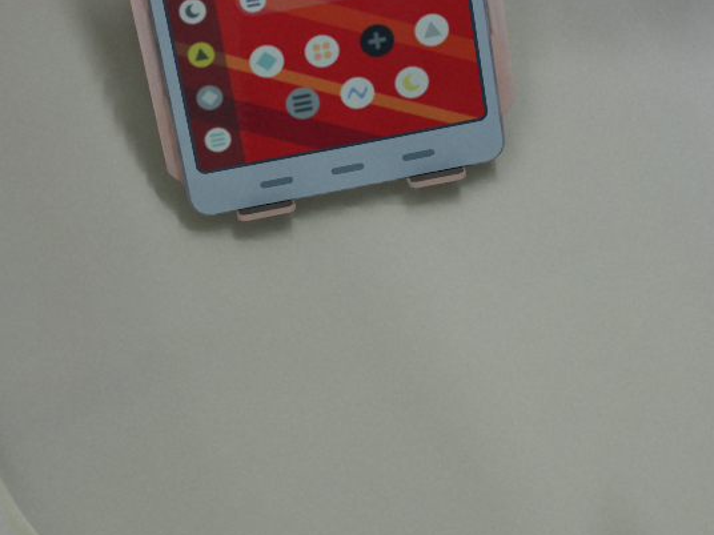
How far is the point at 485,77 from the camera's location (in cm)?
110.0

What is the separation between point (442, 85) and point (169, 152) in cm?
11.6

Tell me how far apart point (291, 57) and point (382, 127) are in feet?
0.163

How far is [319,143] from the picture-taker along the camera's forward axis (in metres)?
1.103

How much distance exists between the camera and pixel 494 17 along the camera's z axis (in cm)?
109.6

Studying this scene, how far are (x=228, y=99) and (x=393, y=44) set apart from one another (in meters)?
0.071

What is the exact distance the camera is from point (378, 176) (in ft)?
3.654

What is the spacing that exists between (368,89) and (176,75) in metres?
0.079

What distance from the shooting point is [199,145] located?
1097 mm

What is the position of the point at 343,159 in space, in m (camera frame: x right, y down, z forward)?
(-0.006, -0.045, 1.108)

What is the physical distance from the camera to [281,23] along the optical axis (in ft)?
3.537

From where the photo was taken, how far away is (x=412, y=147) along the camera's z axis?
1.109 m

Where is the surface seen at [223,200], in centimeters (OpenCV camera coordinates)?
(-5.6, -2.8, 111.0)

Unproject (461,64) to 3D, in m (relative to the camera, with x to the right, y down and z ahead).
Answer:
(0.043, -0.083, 1.096)

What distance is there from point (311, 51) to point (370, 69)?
0.026m

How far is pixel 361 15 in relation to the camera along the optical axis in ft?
3.545

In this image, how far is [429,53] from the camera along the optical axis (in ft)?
3.582

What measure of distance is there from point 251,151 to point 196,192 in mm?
29
